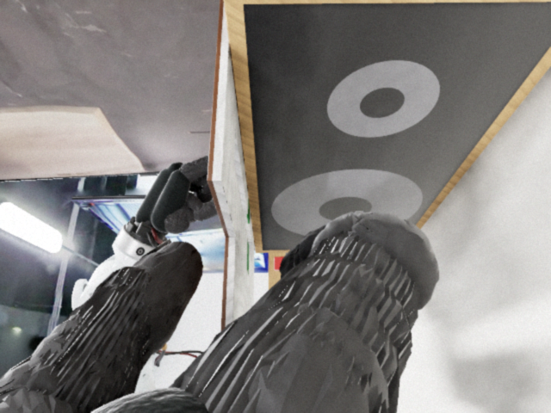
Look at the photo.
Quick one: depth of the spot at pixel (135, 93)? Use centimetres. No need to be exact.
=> The estimated depth of the spot at pixel (135, 93) from the camera is 103 cm.
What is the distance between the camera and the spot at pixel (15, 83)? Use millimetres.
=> The spot at pixel (15, 83) is at a depth of 983 mm.
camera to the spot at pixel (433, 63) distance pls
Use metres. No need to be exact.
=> The camera is separated from the spot at pixel (433, 63) by 0.10 m.
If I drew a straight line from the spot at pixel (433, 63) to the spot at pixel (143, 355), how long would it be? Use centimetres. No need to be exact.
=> Measured point to point, the spot at pixel (433, 63) and the spot at pixel (143, 355) are 10 cm apart.
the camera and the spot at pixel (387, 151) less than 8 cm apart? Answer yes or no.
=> no
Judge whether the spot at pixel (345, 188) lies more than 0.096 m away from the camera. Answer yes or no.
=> yes
